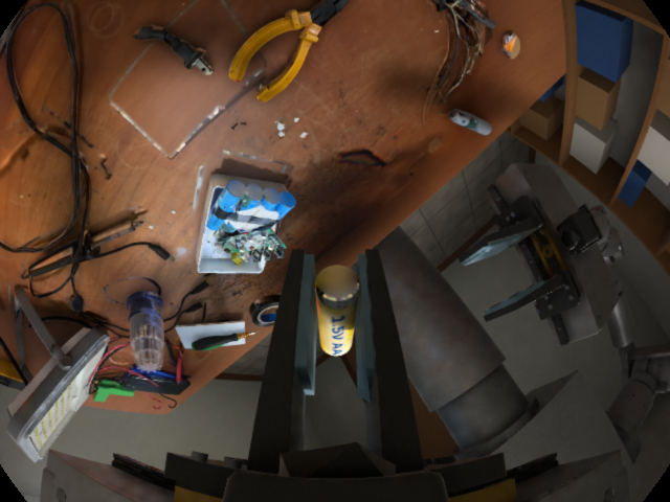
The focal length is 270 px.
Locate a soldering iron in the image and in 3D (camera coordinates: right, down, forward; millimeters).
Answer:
[63,259], at (-289, 9, 189)

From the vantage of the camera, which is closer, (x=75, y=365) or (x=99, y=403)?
(x=75, y=365)

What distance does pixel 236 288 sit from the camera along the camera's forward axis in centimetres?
37.5

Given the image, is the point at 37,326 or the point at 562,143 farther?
the point at 562,143

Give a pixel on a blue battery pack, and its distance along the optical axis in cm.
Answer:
(252, 199), 23.4 cm

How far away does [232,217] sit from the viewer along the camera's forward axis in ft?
0.829

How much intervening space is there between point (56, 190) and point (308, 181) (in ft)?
0.918

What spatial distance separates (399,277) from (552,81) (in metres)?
0.501

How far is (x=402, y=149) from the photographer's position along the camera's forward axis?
1.075 ft

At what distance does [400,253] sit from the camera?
1.570 feet

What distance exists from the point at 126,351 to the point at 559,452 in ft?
2.305

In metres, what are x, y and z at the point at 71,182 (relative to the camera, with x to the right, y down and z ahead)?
(-0.249, -0.065, 0.168)

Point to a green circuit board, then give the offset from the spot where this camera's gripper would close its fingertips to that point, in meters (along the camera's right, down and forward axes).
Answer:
(243, 243), offset (-0.105, -0.019, 0.203)

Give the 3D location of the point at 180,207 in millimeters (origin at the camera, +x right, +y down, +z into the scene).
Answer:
(-161, -45, 252)

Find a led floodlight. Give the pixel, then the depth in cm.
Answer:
(72, 375), 19.5 cm

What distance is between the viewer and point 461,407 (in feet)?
1.069

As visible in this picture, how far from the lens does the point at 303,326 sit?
69 mm

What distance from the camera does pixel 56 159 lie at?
14.5 cm

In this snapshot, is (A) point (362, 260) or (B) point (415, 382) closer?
(A) point (362, 260)

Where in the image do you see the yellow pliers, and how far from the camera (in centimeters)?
(303, 19), 16.4 centimeters

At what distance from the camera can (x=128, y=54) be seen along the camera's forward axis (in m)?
0.130

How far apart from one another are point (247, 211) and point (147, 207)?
0.110m
